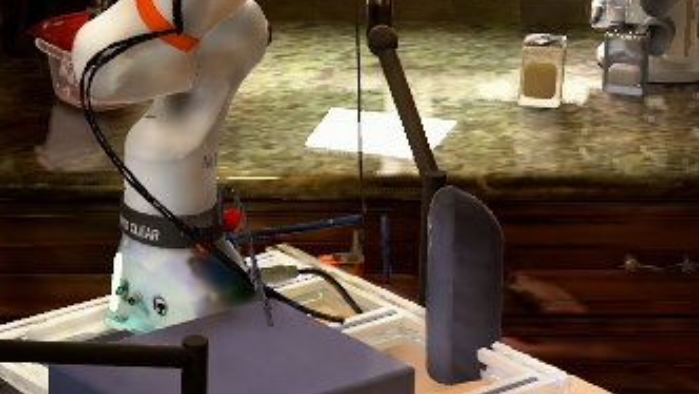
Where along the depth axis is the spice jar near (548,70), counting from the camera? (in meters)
4.41 m.

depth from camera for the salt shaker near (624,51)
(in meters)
4.46 m.

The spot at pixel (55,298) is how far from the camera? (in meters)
4.21 m.

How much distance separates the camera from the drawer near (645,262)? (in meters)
4.27 m.

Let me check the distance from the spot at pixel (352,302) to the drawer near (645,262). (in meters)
0.48 m.

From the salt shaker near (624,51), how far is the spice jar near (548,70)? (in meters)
0.12 m.

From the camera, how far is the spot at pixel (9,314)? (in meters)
4.22 m.

